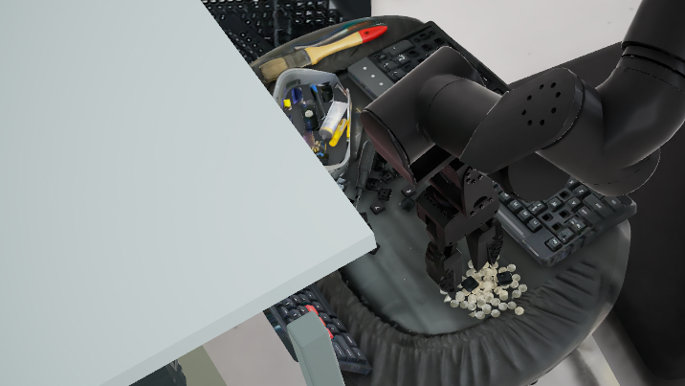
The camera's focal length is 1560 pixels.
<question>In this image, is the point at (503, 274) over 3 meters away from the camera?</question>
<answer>no</answer>
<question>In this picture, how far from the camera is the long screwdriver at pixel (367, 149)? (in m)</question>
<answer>The long screwdriver at pixel (367, 149) appears at a camera distance of 2.06 meters.</answer>
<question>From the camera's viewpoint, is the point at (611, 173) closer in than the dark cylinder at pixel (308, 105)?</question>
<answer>yes</answer>
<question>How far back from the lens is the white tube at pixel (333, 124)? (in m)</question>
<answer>Along the camera's viewing axis, the white tube at pixel (333, 124) is 2.10 meters out.</answer>
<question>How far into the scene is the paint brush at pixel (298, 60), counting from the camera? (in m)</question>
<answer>Seen from the camera, the paint brush at pixel (298, 60) lies at a depth of 2.18 meters.</answer>
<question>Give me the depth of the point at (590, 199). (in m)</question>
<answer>The image puts the point at (590, 199) at a depth of 1.95 meters.</answer>
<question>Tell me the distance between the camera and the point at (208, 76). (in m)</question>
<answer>The depth of the point at (208, 76) is 1.36 meters.</answer>
